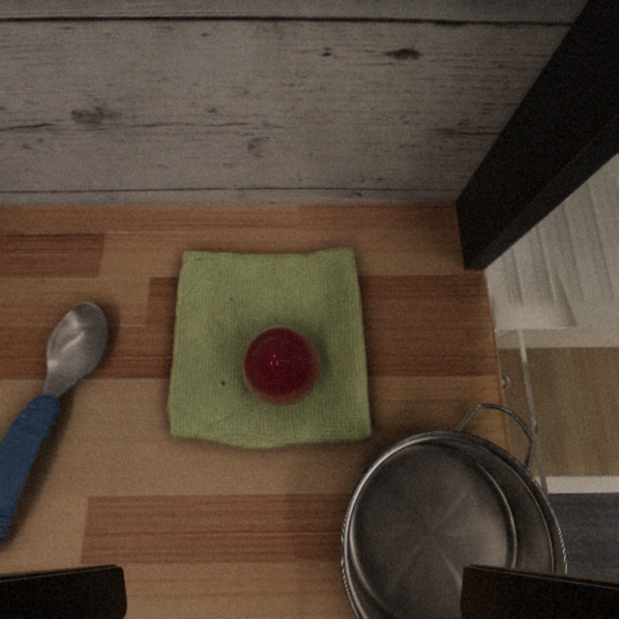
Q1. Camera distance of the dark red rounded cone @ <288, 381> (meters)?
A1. 0.182 meters

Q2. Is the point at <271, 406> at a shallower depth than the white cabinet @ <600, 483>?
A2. Yes

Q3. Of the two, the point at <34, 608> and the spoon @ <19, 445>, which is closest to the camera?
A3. The point at <34, 608>

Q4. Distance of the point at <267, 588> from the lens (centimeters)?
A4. 19.5 centimeters

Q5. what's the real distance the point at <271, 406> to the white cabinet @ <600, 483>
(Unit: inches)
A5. 11.4 inches

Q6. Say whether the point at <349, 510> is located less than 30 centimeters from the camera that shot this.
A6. Yes

